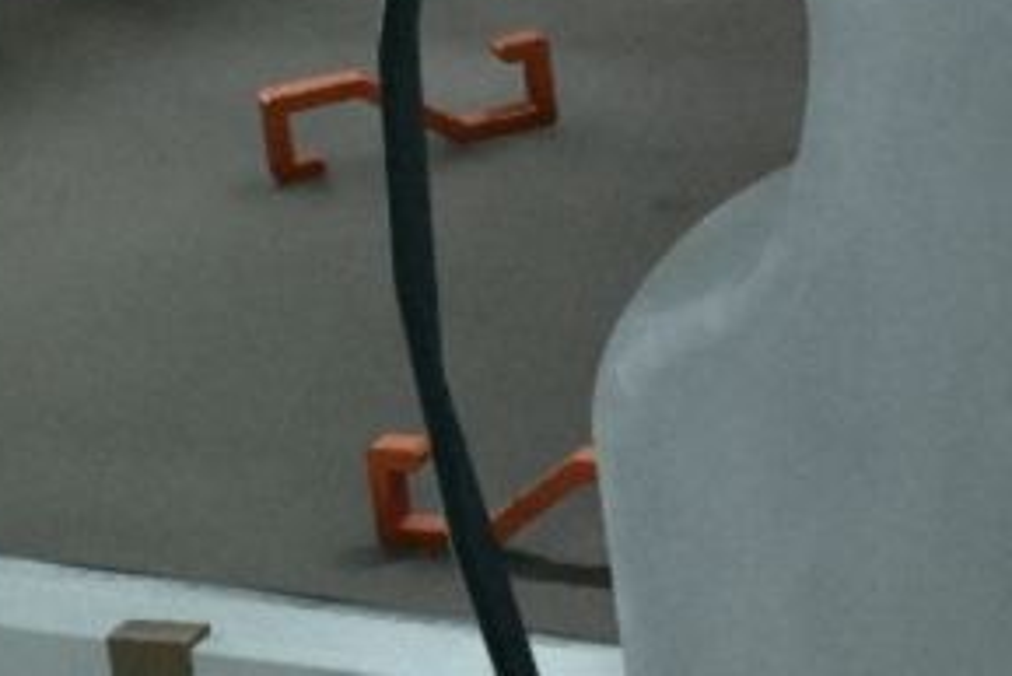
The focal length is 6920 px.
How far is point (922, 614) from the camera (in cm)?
98.3
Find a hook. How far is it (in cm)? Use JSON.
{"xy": [383, 478], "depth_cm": 129.6}
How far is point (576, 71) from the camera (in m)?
1.556
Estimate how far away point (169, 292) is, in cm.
145.5
